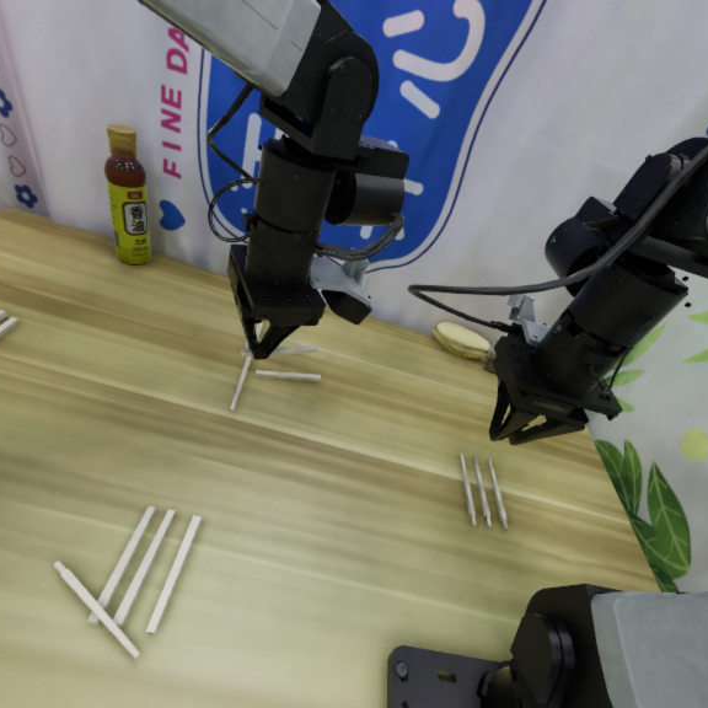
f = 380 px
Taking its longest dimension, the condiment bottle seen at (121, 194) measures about 15.4cm.
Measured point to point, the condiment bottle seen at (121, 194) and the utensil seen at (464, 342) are 55.5cm apart.
